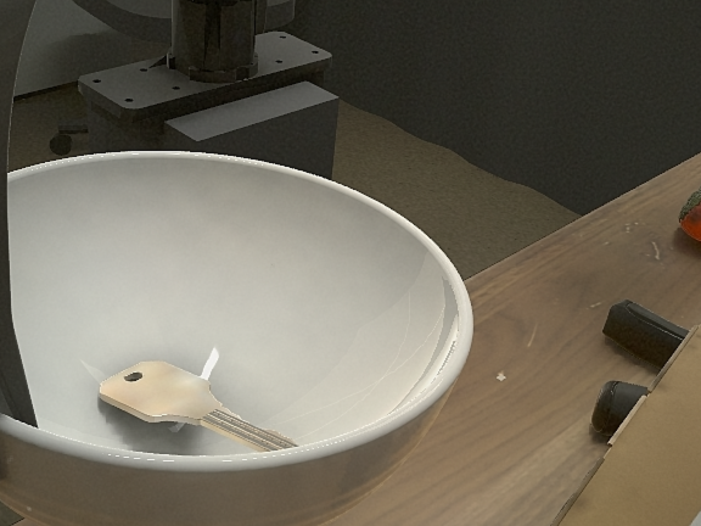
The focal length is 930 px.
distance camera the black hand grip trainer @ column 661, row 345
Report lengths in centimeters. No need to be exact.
46
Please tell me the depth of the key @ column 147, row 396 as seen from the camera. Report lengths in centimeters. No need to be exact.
26
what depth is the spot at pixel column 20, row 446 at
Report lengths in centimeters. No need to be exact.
17
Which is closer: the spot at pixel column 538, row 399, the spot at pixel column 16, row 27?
spot at pixel column 16, row 27
